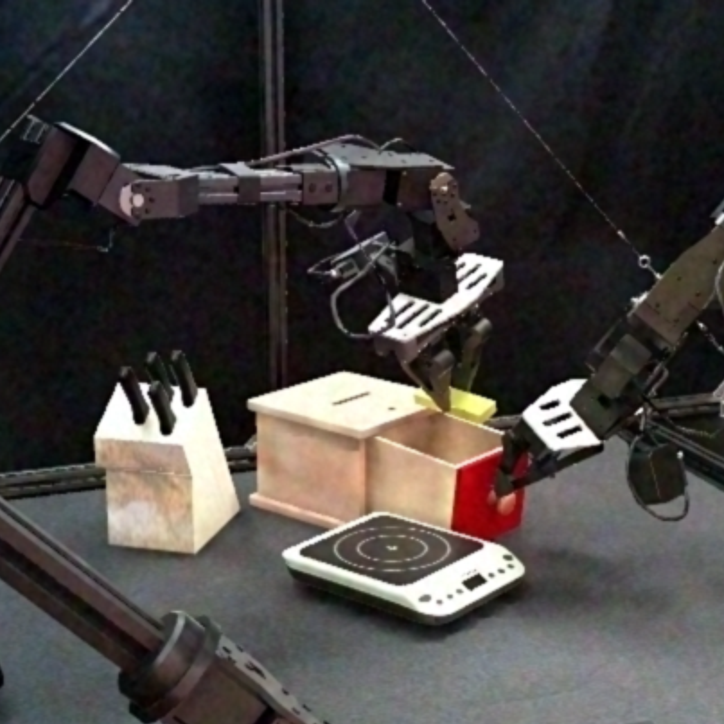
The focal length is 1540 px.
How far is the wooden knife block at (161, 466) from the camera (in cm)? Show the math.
Actual span ≈ 11.5 cm
Opposite edges: (106, 476), (224, 456)
Apparent span = √((224 − 106)² + (476 − 456)²) = 120 px
Distance from the camera = focal length × actual span / apparent span = 1540 × 11.5 / 120 = 147.6 cm
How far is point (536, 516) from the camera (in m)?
1.547
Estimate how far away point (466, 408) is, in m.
1.440
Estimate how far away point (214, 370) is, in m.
1.657
